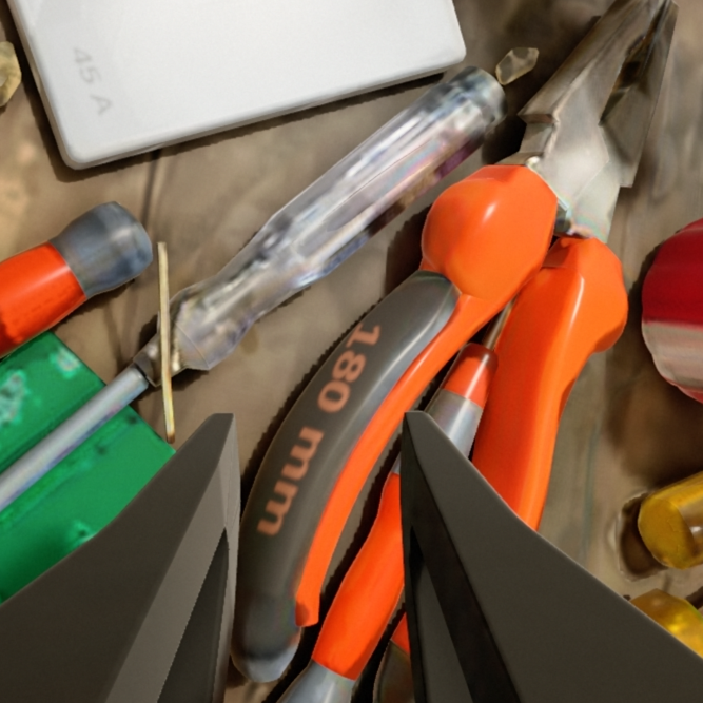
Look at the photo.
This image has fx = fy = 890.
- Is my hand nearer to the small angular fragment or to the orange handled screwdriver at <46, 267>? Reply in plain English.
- Between the orange handled screwdriver at <46, 267> and the small angular fragment, the end-of-arm tool is nearest to the orange handled screwdriver.
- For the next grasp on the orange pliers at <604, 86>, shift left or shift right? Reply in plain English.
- To center on the orange pliers at <604, 86>, the arm must translate right.
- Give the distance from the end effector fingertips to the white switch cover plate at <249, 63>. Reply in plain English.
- The white switch cover plate is located 8.9cm from the end effector's fingertips.
